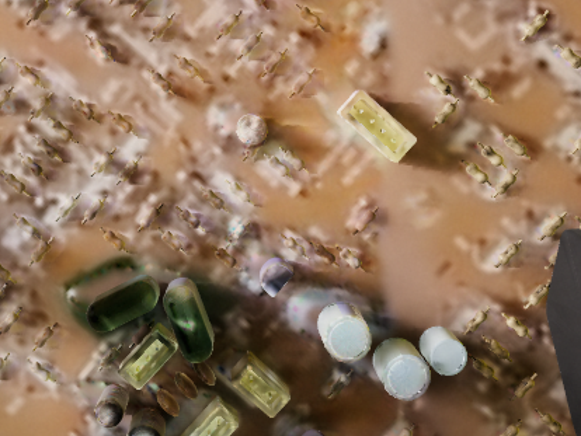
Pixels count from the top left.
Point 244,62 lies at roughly 142 millimetres from the camera.
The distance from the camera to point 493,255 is 147 millimetres.
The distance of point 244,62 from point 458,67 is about 32 millimetres.
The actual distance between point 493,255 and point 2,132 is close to 76 millimetres.
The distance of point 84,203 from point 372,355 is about 50 millimetres.
